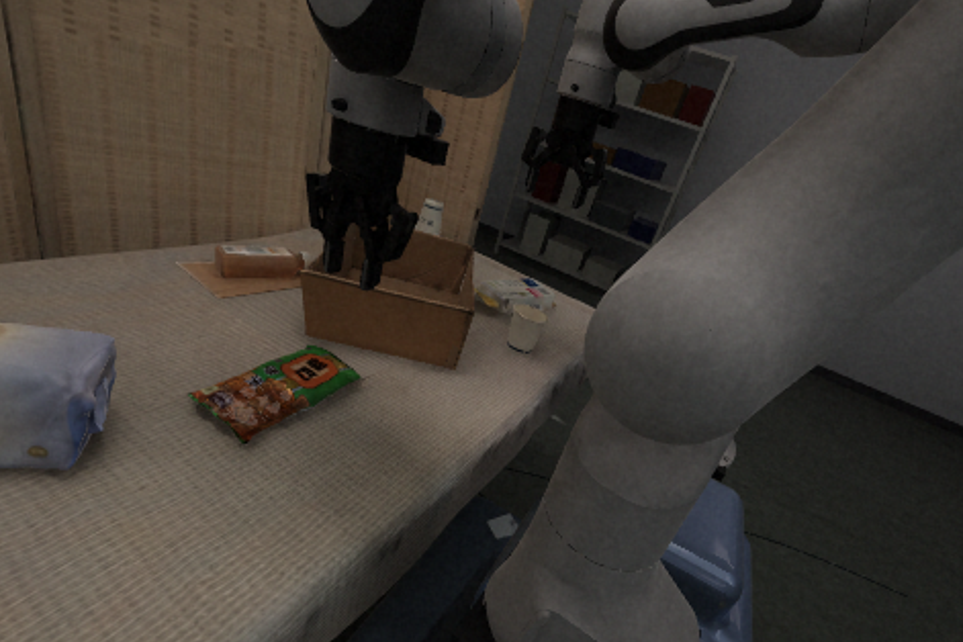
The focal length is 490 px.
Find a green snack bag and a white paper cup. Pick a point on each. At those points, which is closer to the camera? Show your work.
Green snack bag: at (262, 391), depth ≈ 61.2 cm
White paper cup: at (532, 328), depth ≈ 93.5 cm
Depths: 61.2 < 93.5
Answer: green snack bag
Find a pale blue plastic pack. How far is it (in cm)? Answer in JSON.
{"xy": [11, 387], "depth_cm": 42.7}
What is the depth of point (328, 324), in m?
0.792
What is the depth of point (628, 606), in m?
0.391
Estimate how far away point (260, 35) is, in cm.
95.5
